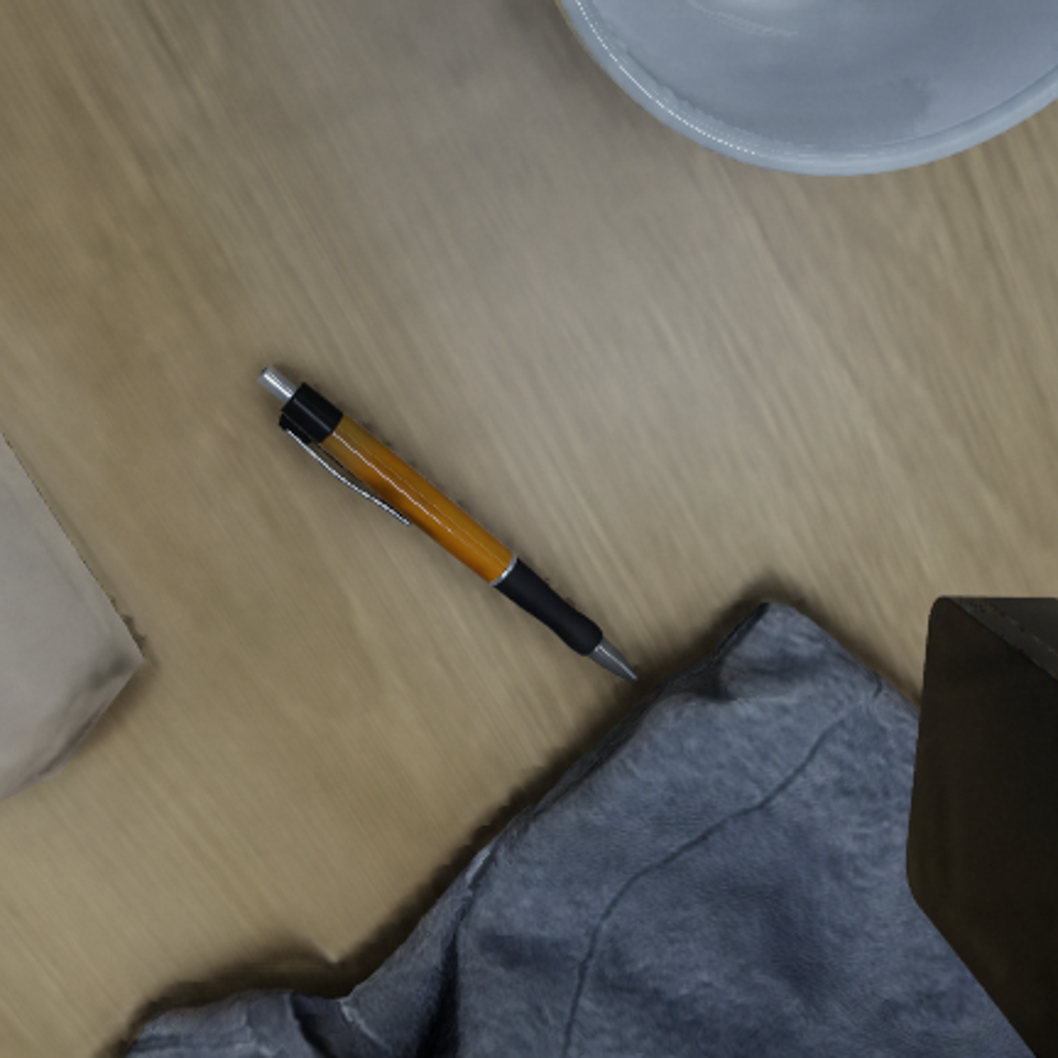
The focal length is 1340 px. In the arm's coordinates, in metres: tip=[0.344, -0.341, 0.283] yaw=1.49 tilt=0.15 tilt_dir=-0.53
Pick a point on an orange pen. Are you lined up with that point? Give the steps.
Orange pen: pixel (410, 486)
Spot straight below the gripper: (442, 182)
Offset right in the image ~ -0.007 m
Offset up in the image ~ -0.079 m
Image right, in the arm's axes = (cos(yaw), sin(yaw)) = (cos(1.49), sin(1.49)) = (0.081, 0.997)
Image up, in the arm's axes = (-sin(yaw), cos(yaw)) = (-0.997, 0.081)
Move = offset right * image right + offset up * image up = -0.007 * (0.081, 0.997) + (-0.079) * (-0.997, 0.081) = (0.078, -0.013) m
Goal = tip + move = (0.344, -0.341) + (0.078, -0.013) = (0.422, -0.354) m
Distance to move = sqrt(0.078**2 + (-0.013)**2) = 0.079 m
Lined up (within 0.02 m)? 0.079 >= 0.02, so no
